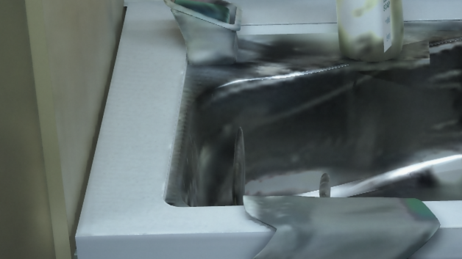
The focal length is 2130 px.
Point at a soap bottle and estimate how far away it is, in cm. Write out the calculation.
Pixel: (362, 0)
Edge pixels: (336, 10), (403, 7)
Apparent span = √((403 − 336)² + (10 − 7)²) = 67 px
Actual span ≈ 8.6 cm
Distance = focal length × actual span ÷ apparent span = 2130 × 8.6 ÷ 67 = 273.4 cm
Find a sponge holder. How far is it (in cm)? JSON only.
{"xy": [222, 48], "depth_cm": 275.7}
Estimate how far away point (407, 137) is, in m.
2.828
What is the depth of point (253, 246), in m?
2.368
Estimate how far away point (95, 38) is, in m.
2.635
